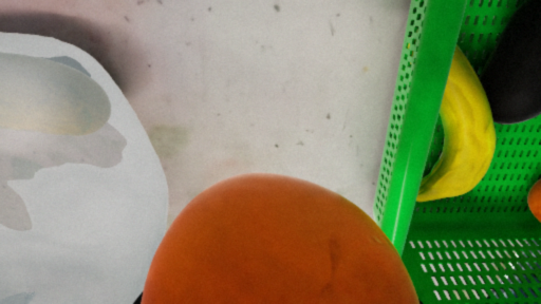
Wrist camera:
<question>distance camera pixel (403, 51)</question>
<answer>21.5 centimeters</answer>
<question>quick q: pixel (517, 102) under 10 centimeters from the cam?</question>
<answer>No</answer>
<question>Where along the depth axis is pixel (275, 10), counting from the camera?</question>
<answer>21.2 centimeters</answer>
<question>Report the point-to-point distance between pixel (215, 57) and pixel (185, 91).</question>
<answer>3.5 centimeters</answer>
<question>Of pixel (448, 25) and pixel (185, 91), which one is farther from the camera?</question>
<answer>Pixel (185, 91)</answer>
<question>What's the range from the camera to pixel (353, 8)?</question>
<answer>21.4 centimeters</answer>
